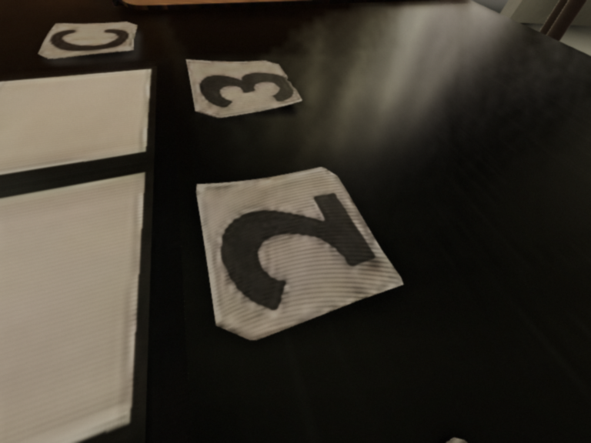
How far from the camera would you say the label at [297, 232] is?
Depth: 8.1 centimetres.

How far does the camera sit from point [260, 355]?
6.1 centimetres, roughly.

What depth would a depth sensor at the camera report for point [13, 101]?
About 11.5 centimetres from the camera.

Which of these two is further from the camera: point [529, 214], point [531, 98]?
Point [531, 98] is the more distant one.

